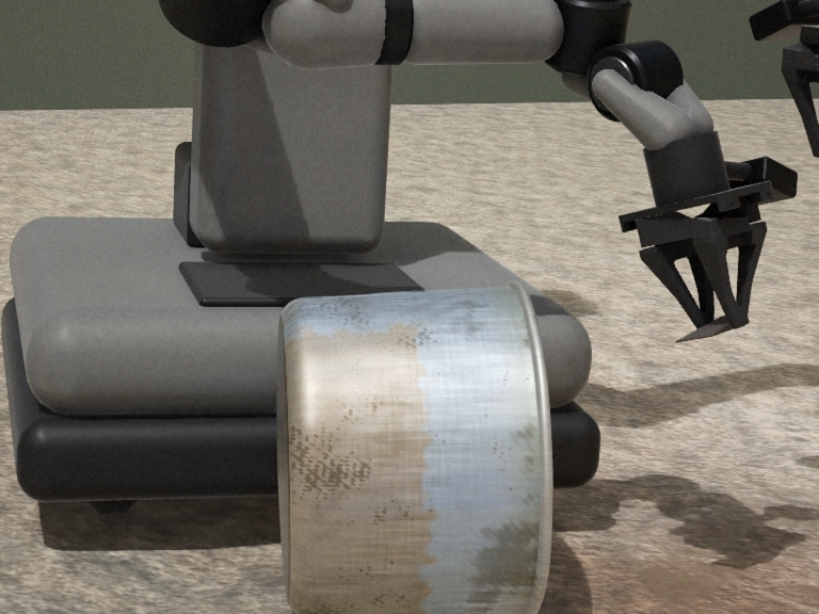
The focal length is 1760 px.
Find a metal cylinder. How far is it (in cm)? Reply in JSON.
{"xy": [368, 409], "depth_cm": 118.1}
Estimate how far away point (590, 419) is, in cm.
149.6
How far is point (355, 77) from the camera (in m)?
1.538
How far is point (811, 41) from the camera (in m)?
1.385
